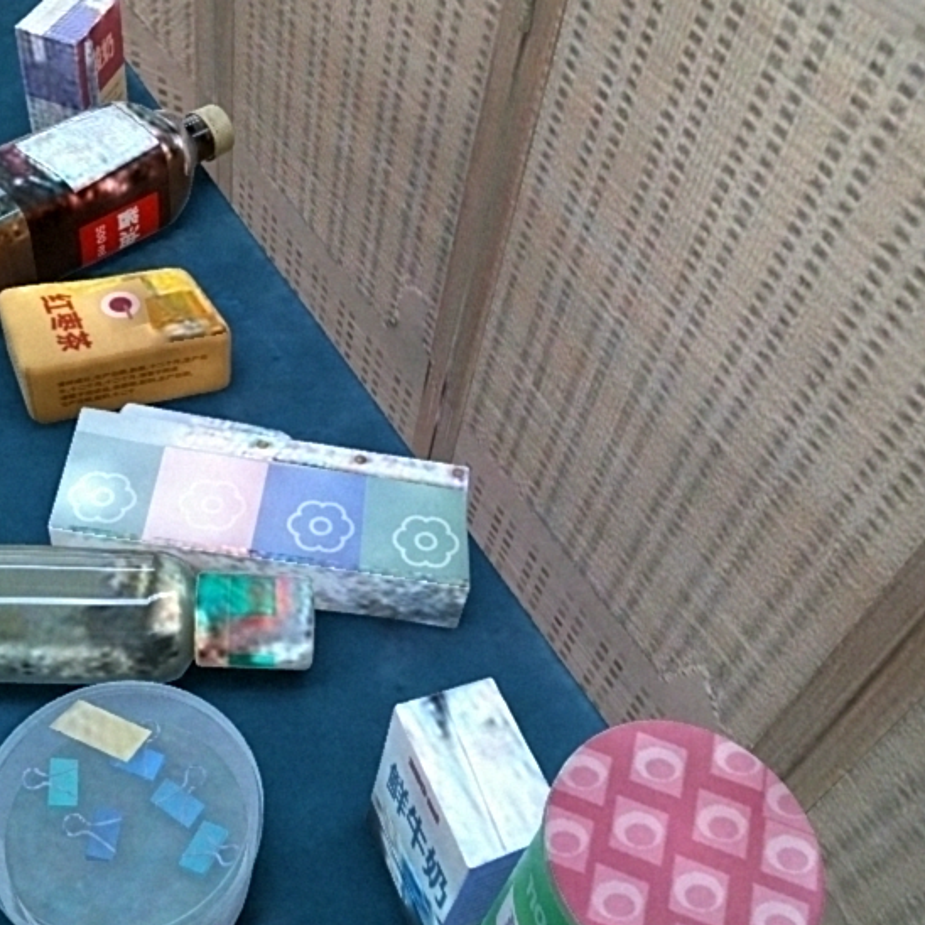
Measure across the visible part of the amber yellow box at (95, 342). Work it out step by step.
Physical size ≈ 11.1 cm
Endpoints: (10, 359), (222, 318)
Size in pixels = √((222 - 10)² + (359 - 318)²) = 216 px
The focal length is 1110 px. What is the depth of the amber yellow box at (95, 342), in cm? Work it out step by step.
Distance = focal length · physical size / size in pixels = 1110 · 11.1 / 216 = 57.0 cm
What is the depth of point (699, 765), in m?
0.294
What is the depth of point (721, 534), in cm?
79.1
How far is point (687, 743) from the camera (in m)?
0.298
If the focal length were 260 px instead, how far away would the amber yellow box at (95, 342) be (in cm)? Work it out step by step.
Distance = focal length · physical size / size in pixels = 260 · 11.1 / 216 = 13.4 cm
